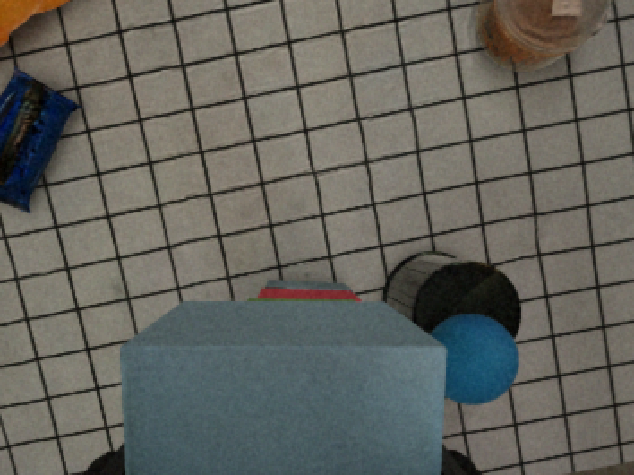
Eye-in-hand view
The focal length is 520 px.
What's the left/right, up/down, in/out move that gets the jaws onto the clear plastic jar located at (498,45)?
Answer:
0.180 m to the right, 0.218 m up, 0.316 m forward
